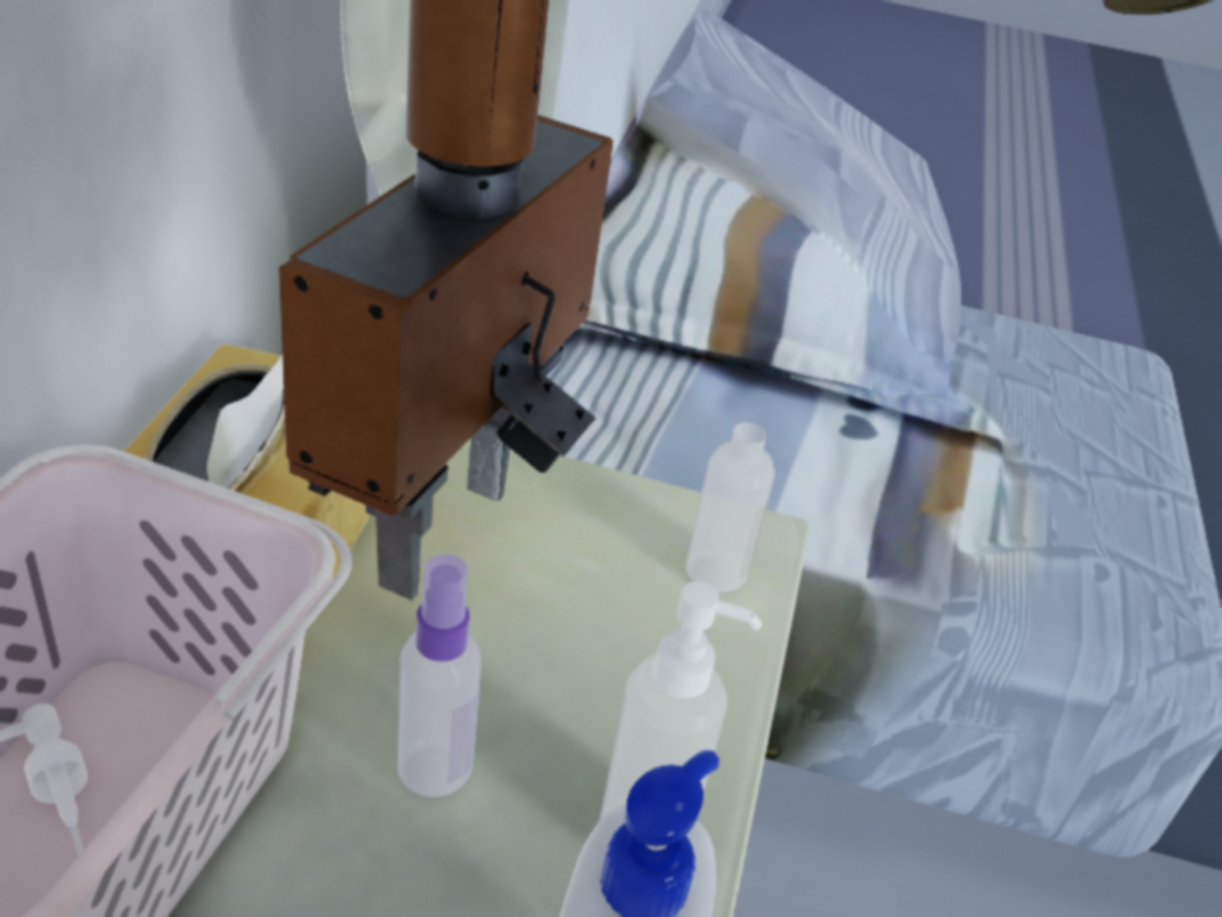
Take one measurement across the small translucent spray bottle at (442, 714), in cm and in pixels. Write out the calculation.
Actual span ~ 3.7 cm
Endpoints: (399, 713), (477, 715)
Span in pixels = sqrt((477 - 399)**2 + (715 - 713)**2) = 78 px
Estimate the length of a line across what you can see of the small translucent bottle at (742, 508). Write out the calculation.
Actual span ~ 3.9 cm
Endpoints: (700, 499), (765, 514)
Span in pixels = sqrt((765 - 700)**2 + (514 - 499)**2) = 67 px
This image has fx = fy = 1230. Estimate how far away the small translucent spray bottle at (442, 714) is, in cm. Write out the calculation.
Distance from the camera = focal length * actual span / span in pixels = 1230 * 3.7 / 78 = 58.3 cm
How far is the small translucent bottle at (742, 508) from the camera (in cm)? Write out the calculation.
Distance from the camera = focal length * actual span / span in pixels = 1230 * 3.9 / 67 = 71.6 cm
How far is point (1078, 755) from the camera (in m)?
0.953
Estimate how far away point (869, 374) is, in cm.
112.7
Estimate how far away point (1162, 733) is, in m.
0.919
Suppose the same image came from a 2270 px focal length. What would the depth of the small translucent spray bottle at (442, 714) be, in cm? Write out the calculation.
Distance from the camera = focal length * actual span / span in pixels = 2270 * 3.7 / 78 = 107.7 cm
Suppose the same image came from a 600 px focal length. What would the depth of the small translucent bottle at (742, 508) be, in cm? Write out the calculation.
Distance from the camera = focal length * actual span / span in pixels = 600 * 3.9 / 67 = 34.9 cm
